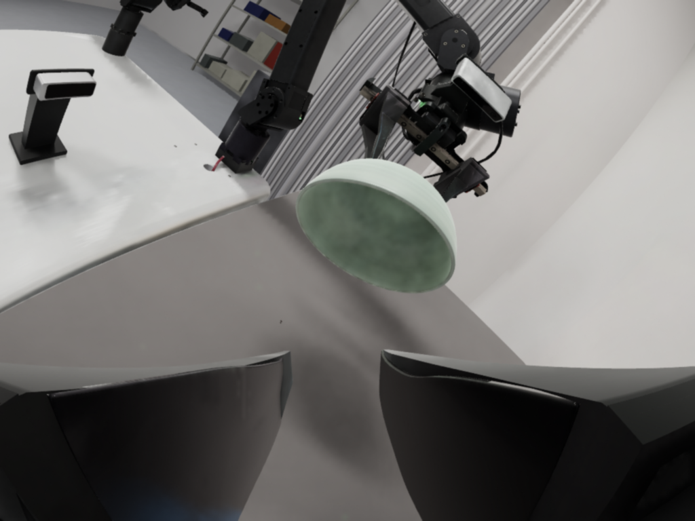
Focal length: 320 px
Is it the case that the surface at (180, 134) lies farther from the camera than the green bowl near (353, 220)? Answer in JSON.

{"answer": true}

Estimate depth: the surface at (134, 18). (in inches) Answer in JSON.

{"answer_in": 18.1}

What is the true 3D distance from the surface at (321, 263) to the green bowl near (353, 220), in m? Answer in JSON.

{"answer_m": 0.176}

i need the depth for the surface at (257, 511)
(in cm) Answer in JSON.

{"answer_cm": 17.1}

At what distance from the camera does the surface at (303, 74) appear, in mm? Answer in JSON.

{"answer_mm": 420}

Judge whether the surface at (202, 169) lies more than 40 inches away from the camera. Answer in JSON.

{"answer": false}

